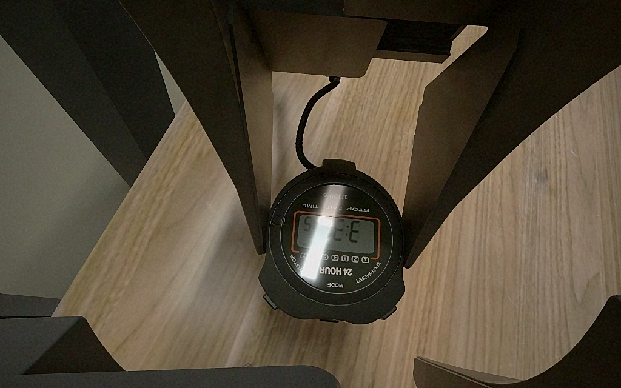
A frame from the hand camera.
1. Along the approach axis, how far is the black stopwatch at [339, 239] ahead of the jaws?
0.008 metres
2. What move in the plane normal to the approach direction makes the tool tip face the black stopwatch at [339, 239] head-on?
Right 0.001 metres; up 0.063 metres
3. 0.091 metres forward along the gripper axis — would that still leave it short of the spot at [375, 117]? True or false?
True
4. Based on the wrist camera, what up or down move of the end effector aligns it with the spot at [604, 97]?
Up 0.096 metres
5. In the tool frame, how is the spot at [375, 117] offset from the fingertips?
Right 0.048 metres; up 0.085 metres; forward 0.193 metres
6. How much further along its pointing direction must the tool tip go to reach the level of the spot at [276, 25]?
0.005 metres
